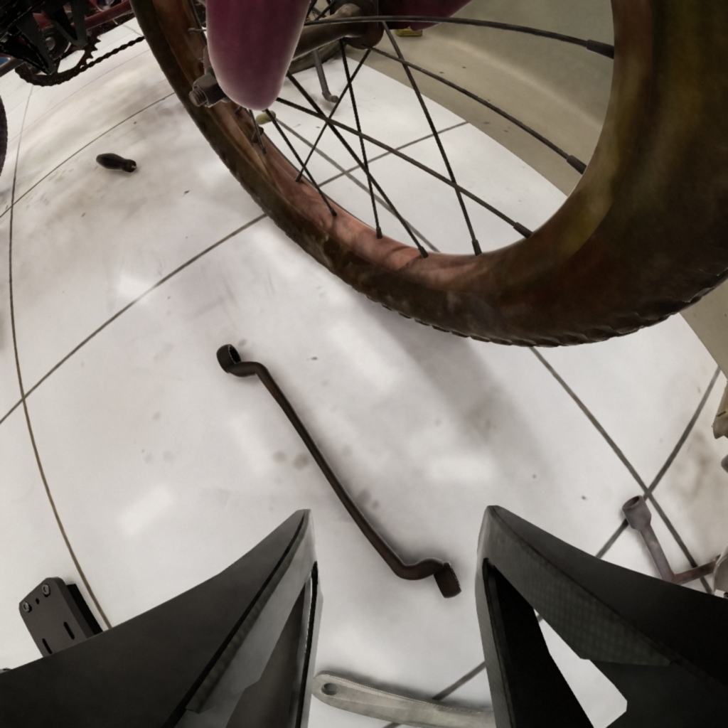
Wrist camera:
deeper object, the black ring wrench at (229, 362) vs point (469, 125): point (469, 125)
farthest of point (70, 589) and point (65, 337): point (65, 337)
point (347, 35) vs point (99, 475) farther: point (99, 475)
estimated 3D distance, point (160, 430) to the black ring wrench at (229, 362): 3 inches
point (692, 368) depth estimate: 10 inches
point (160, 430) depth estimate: 10 inches
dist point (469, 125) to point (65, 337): 20 inches
